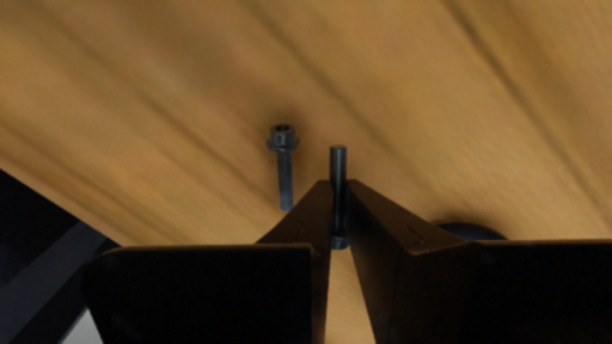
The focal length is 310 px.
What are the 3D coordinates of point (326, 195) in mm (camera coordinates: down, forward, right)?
(7, 92, 6)

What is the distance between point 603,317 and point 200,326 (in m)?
0.050

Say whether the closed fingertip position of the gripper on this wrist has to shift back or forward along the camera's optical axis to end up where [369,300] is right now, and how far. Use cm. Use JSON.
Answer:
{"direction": "back", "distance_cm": 3.0}

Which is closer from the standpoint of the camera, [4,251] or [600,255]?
[600,255]

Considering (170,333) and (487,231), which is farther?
(487,231)

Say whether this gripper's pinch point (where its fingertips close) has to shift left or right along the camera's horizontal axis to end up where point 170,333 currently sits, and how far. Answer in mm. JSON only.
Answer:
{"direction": "left", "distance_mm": 29}

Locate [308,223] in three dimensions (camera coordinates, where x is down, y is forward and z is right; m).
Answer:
(0.012, 0.072, 0.001)

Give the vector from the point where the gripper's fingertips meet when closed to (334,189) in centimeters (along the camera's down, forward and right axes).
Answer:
(-0.2, -0.7, -0.1)

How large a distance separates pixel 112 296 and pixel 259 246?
0.066 feet

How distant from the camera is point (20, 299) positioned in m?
0.211

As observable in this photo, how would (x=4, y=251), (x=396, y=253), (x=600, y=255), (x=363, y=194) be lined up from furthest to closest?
(x=4, y=251)
(x=363, y=194)
(x=396, y=253)
(x=600, y=255)

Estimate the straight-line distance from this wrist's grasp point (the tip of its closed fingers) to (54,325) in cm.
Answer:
87.9

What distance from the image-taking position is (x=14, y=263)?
0.178 metres

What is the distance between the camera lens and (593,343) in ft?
0.115

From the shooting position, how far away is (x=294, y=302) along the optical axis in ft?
0.132

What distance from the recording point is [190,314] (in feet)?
0.135

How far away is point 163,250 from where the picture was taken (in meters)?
0.037

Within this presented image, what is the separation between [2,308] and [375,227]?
0.785 feet

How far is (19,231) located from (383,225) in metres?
0.229

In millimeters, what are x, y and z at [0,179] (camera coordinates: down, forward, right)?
(5, 209, -203)

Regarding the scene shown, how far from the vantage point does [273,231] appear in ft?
0.225

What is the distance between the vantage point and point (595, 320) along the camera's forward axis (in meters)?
0.038

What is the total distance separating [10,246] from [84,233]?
0.079 metres

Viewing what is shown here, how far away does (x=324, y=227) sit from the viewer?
0.230 ft

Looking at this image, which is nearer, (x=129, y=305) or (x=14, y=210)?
(x=129, y=305)

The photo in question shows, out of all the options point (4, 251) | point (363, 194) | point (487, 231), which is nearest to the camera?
point (363, 194)
